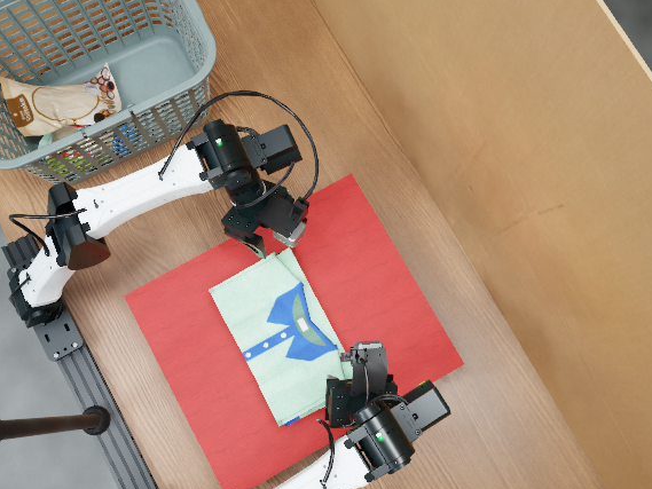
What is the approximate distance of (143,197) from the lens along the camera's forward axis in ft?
3.13

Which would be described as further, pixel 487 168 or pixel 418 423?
pixel 487 168

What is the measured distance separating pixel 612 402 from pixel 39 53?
3.940 feet

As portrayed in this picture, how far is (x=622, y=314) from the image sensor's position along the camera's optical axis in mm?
900

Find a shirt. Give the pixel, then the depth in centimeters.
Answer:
(297, 345), 126.3 centimeters

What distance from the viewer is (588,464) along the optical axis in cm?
132.9

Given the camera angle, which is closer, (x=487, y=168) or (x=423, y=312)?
(x=487, y=168)

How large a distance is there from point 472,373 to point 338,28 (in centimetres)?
74.6

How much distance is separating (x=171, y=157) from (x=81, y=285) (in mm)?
553

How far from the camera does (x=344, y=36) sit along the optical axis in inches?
56.51

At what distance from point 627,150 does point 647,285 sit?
18.3 cm

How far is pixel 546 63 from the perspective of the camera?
2.532ft

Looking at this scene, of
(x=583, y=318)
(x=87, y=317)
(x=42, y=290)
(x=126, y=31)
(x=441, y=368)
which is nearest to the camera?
(x=583, y=318)

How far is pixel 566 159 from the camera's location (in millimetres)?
836

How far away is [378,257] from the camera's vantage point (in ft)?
4.30

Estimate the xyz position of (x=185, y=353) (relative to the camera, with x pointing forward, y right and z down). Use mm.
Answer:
(1272, -254, 197)

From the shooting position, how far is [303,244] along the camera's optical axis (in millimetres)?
1315

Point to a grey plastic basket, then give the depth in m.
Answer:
(136, 69), 1.470 m

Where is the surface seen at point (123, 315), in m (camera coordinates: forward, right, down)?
(1.372, -0.395, 0.138)
